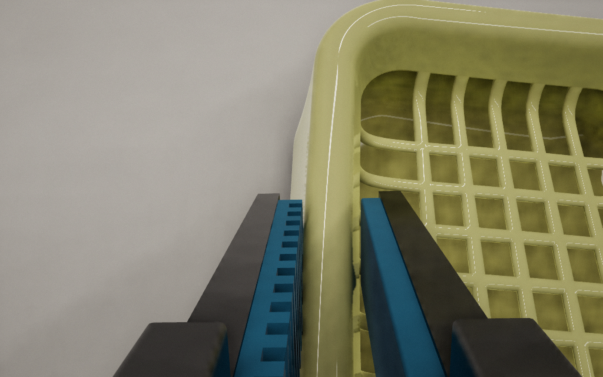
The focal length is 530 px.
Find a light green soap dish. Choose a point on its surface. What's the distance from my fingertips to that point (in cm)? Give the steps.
Where the fingertips would meet: at (329, 242), depth ≈ 8.9 cm
Light green soap dish: at (329, 242), depth ≈ 8.3 cm
Ahead = object depth - fingertip depth = 8.3 - 8.9 = -0.6 cm
Right of the fingertips ≈ 0.0 cm
Down from the fingertips ≈ -0.1 cm
Straight-line distance = √(ahead² + right² + down²) = √((-0.6)² + 0.0² + (-0.1)²) = 0.6 cm
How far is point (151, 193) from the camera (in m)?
0.12
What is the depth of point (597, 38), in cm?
11.2
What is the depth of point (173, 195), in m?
0.12
